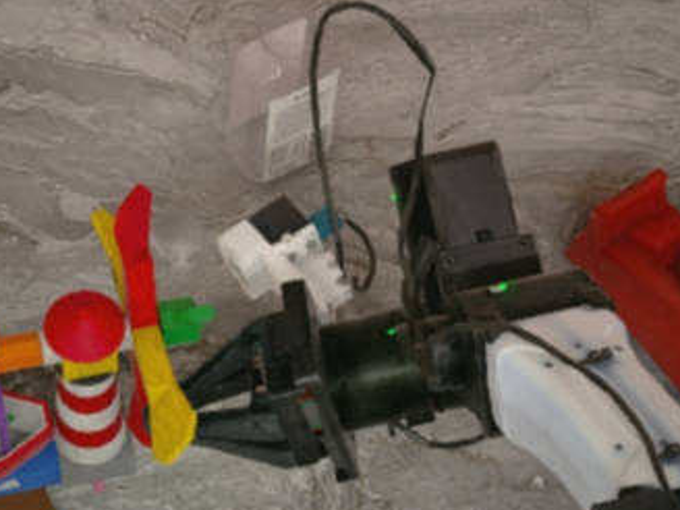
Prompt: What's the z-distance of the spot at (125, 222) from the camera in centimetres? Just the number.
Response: 118

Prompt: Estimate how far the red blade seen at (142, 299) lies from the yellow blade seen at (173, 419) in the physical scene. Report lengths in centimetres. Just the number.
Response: 7

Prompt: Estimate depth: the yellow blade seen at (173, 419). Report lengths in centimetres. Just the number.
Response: 119

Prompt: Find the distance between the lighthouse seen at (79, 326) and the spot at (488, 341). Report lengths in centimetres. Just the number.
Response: 22

